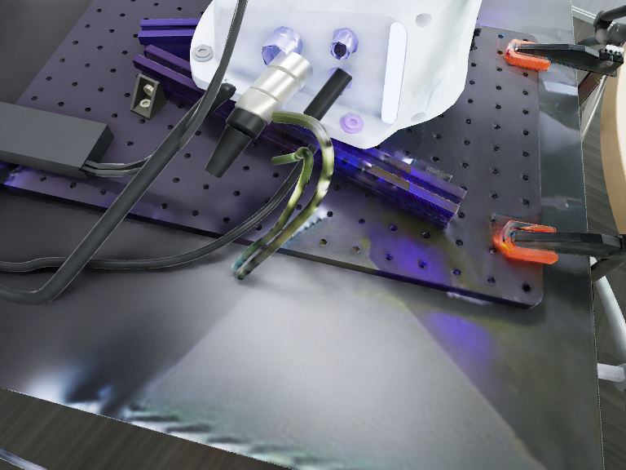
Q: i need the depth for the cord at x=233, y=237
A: The depth is 31.9 centimetres.
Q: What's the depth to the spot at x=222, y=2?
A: I'd estimate 29.2 centimetres.
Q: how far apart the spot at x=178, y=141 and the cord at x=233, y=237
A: The distance is about 7.8 centimetres.
